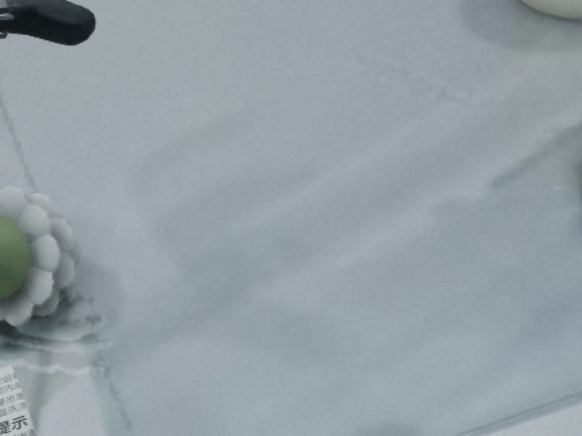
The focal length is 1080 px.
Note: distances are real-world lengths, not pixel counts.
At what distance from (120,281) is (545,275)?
173 millimetres

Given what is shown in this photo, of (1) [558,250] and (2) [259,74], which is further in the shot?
(2) [259,74]

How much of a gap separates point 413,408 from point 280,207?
0.401 ft

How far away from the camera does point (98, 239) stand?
474mm

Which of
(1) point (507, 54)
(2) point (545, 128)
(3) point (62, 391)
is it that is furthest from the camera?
(1) point (507, 54)

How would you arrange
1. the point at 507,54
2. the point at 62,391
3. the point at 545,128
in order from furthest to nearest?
the point at 507,54 → the point at 545,128 → the point at 62,391

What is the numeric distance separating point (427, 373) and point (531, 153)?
13.0 cm

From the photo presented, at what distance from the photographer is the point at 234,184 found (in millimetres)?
489

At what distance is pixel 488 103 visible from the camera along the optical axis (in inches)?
20.01

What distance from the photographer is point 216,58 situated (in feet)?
1.855

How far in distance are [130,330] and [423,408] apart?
0.121m

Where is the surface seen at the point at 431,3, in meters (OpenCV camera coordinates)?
(0.075, -0.114, 0.577)

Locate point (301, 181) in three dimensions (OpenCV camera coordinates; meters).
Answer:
(0.004, -0.016, 0.485)

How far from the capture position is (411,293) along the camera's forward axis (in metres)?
0.428

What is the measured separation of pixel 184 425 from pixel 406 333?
90mm

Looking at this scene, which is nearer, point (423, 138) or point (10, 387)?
point (10, 387)

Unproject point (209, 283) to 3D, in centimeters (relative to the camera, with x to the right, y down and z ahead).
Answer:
(-3.3, 2.7, 44.5)

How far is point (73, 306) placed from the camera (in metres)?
0.446

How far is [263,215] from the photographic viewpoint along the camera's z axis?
18.57 inches

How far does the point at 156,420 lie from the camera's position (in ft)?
1.305

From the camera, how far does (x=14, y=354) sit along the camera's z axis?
43.0 cm

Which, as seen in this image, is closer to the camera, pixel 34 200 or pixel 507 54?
pixel 34 200

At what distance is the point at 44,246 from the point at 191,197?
0.286 feet
